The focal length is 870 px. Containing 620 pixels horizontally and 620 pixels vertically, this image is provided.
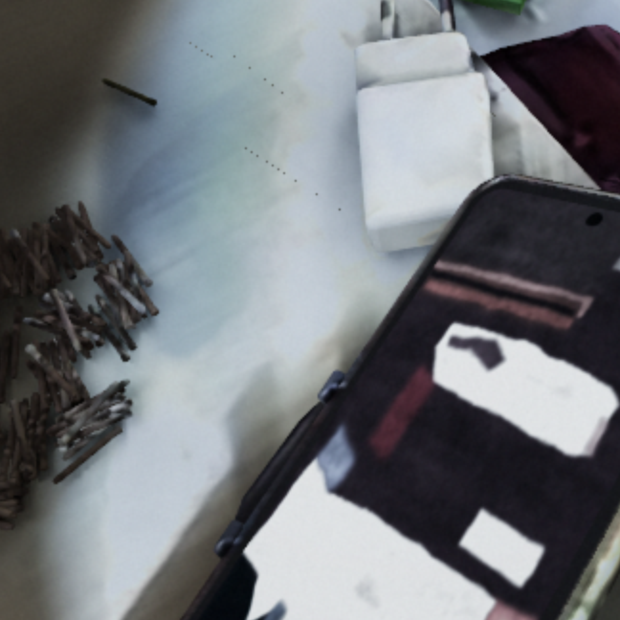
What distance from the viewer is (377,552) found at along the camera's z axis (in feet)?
0.559

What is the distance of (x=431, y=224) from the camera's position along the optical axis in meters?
0.223

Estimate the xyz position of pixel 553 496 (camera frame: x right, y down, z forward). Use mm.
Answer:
(43, 33, 152)

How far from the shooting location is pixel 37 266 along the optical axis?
9.82 inches

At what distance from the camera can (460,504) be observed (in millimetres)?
164

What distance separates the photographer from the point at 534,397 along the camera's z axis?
0.166 meters

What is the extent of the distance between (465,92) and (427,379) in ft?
0.286

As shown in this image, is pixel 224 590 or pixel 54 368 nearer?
pixel 224 590

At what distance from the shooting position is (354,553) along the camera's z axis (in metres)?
0.174

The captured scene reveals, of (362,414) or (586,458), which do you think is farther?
(362,414)

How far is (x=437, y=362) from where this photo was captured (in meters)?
0.187

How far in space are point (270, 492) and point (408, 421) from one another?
0.036m

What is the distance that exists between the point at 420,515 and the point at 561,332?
45mm

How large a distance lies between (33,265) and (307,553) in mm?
118

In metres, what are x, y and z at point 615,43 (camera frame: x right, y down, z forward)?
(0.146, -0.128, 0.396)

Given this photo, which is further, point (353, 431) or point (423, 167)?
point (423, 167)

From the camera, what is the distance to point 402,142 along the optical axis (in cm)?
22.8

